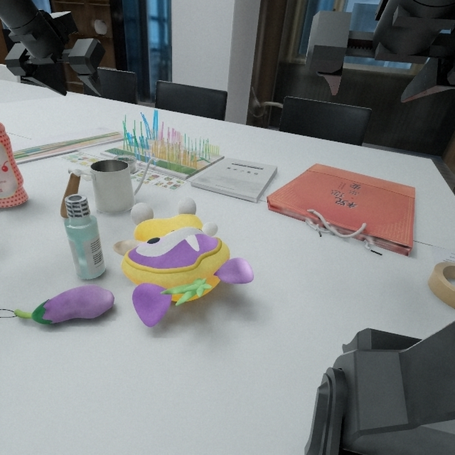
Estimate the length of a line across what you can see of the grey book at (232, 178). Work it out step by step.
Physical span ≈ 18.0 cm
Opposite edges: (202, 173), (268, 185)
Apparent span = √((268 − 202)² + (185 − 173)²) = 67 px
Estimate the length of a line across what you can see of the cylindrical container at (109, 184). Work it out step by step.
Physical span ≈ 11.4 cm
Opposite edges: (107, 160), (112, 213)
Apparent span = √((112 − 107)² + (213 − 160)²) = 53 px
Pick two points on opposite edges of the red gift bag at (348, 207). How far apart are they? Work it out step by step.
Physical span ≈ 30.6 cm
Opposite edges: (276, 189), (413, 224)
Apparent span = √((413 − 276)² + (224 − 189)²) = 141 px
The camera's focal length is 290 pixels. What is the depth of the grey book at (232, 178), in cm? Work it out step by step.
Depth = focal length × physical span ÷ apparent span = 290 × 18.0 ÷ 67 = 77.9 cm
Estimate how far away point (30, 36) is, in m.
0.47
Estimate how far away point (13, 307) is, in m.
0.37
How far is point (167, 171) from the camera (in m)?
0.78
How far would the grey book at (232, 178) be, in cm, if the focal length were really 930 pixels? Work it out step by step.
Depth = focal length × physical span ÷ apparent span = 930 × 18.0 ÷ 67 = 249.9 cm
